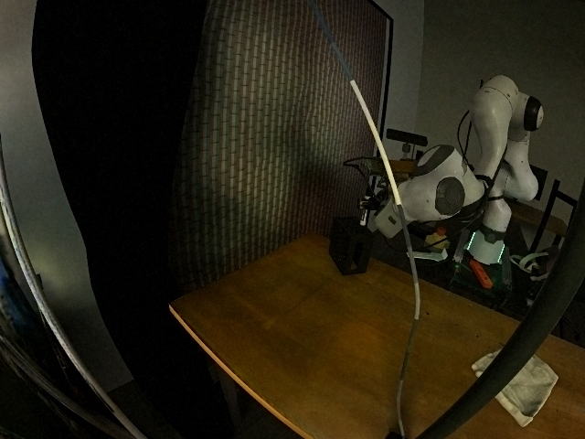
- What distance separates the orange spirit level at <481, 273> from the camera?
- 78.6 centimetres.
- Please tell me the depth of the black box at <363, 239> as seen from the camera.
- 70.9 centimetres.
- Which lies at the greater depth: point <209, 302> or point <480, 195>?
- Point <209, 302>.
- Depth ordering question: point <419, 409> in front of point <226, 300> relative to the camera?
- Yes.
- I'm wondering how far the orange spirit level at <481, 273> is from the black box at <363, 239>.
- 53.7 centimetres.
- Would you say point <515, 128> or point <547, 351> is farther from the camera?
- Point <515, 128>.
